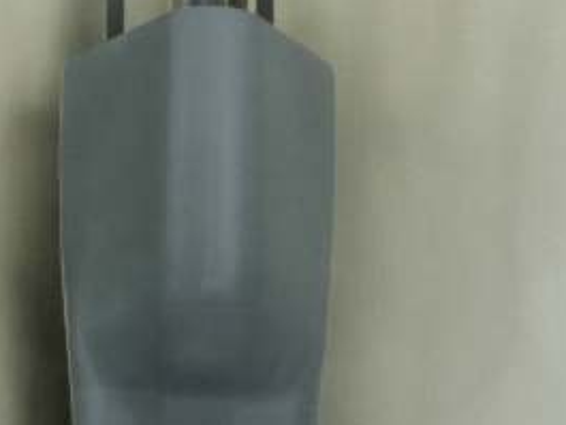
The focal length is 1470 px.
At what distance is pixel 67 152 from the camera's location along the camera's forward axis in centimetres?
11.7

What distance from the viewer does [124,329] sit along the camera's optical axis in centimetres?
10.9

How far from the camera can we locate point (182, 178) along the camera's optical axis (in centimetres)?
10.6

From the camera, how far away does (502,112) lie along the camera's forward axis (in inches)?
5.35

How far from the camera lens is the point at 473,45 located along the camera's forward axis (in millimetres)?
137

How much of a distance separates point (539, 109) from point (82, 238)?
0.046m

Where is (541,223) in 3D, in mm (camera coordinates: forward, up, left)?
(134, -1, -23)

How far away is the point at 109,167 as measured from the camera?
0.368 ft

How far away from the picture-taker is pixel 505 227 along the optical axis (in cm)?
13.4

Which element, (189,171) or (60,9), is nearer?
(189,171)

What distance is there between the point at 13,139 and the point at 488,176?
0.140 ft

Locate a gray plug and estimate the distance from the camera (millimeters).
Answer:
(148, 195), 108 millimeters

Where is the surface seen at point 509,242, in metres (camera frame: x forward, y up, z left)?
(0.133, -0.003, -0.020)

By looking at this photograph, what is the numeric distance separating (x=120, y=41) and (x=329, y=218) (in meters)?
0.022

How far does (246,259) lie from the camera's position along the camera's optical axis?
0.347ft

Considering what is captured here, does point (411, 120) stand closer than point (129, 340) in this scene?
No
